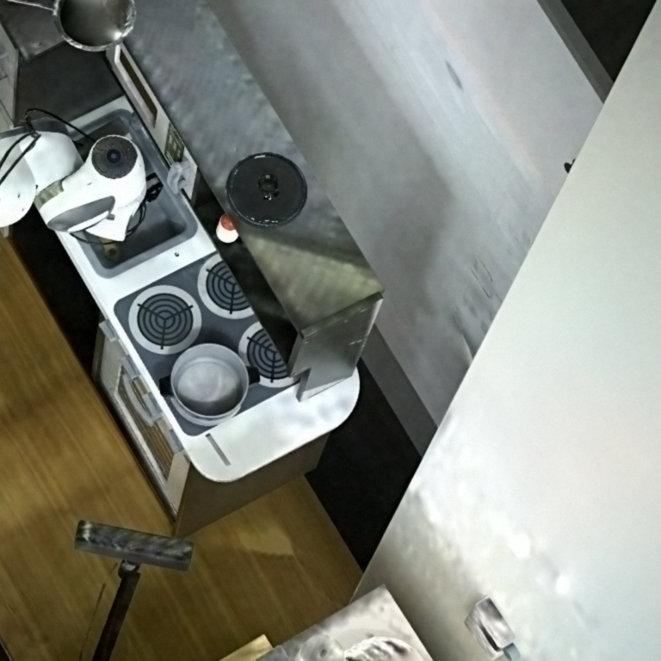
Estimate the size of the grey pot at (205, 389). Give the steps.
True size ≈ 13.0 cm
Edge pixels: (182, 416), (232, 350)
Size in the image = √((232 − 182)² + (416 − 350)²) = 83 px
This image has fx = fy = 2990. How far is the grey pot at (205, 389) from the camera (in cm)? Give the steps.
Distance from the camera = focal length × true size / size in the image = 2990 × 13.0 / 83 = 468.3 cm
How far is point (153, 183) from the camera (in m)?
4.775
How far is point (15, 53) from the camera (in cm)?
457.1
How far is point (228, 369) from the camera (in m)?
4.794
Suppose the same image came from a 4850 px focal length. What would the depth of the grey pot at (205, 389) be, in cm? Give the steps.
Distance from the camera = focal length × true size / size in the image = 4850 × 13.0 / 83 = 759.6 cm
